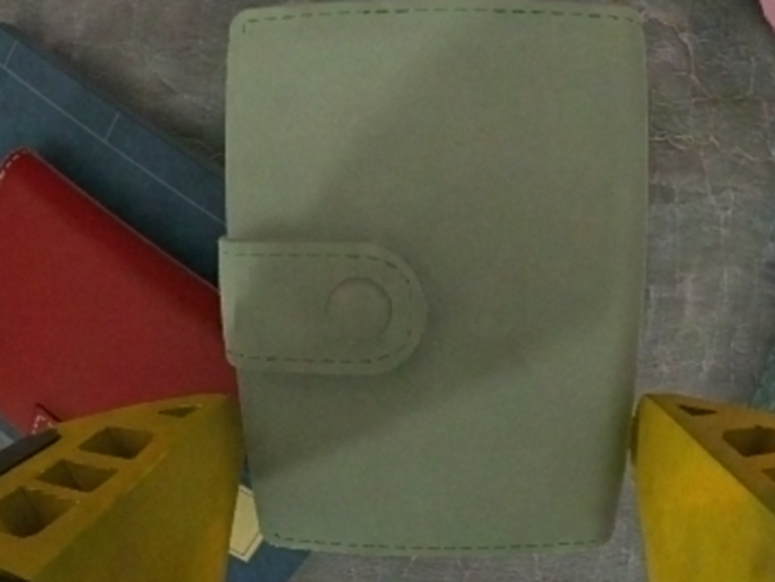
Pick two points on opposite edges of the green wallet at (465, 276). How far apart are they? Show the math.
Actual span ≈ 7.3 cm
Edges: (218, 276), (645, 276)
Apparent span = 645 − 218 = 427 px
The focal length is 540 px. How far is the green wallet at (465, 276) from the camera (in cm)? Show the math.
Depth = focal length × actual span ÷ apparent span = 540 × 7.3 ÷ 427 = 9.2 cm
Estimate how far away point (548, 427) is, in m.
0.09
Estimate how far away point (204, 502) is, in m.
0.08
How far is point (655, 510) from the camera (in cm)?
8.1
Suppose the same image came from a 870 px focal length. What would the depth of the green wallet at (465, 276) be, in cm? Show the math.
Depth = focal length × actual span ÷ apparent span = 870 × 7.3 ÷ 427 = 14.9 cm
